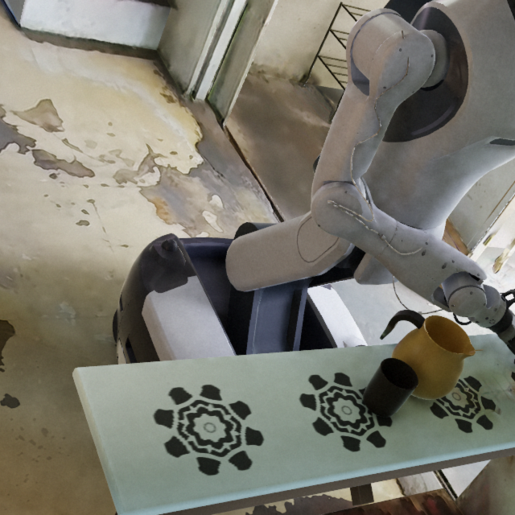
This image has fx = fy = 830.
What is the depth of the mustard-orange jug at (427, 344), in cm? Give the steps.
Real size ≈ 16.3 cm
Edges: (408, 309), (452, 388)
Size in pixels = √((452 − 408)² + (388 − 309)²) = 90 px
Distance = focal length × real size / size in pixels = 830 × 16.3 / 90 = 150.3 cm
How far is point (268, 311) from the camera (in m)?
2.119
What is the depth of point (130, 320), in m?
2.083
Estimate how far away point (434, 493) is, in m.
2.092
